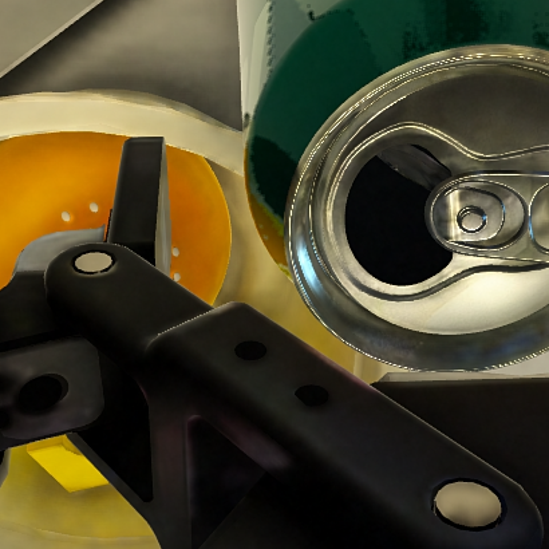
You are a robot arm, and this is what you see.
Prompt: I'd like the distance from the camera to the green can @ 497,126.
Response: 133 mm.

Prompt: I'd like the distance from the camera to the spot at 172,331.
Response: 97 mm.

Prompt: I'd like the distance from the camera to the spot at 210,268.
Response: 253 mm.

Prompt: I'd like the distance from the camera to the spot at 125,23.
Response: 244 mm.

